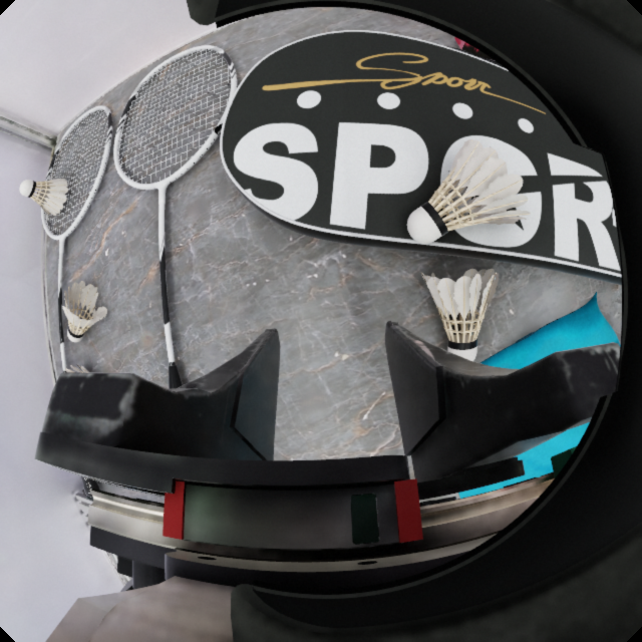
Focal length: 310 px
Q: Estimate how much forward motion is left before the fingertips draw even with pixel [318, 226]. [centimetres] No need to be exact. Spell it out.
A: eleven centimetres
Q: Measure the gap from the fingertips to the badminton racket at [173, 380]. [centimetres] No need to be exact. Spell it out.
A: twenty-three centimetres
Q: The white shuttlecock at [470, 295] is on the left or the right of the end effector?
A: right
